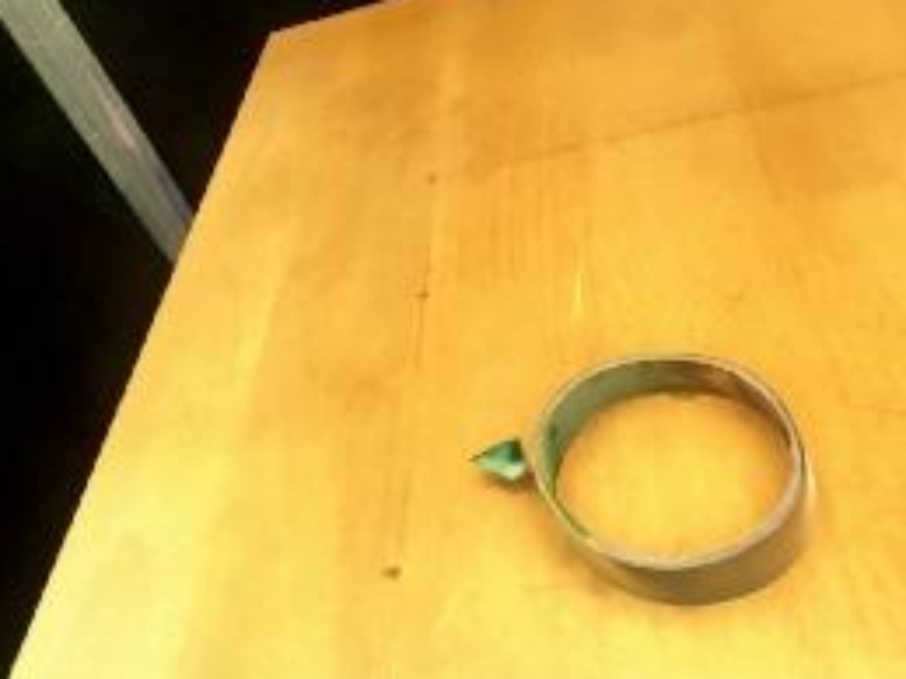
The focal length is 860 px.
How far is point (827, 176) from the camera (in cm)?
36.0
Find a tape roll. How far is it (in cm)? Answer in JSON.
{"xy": [722, 565], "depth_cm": 24.2}
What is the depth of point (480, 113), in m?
0.487
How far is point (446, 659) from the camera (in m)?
0.271
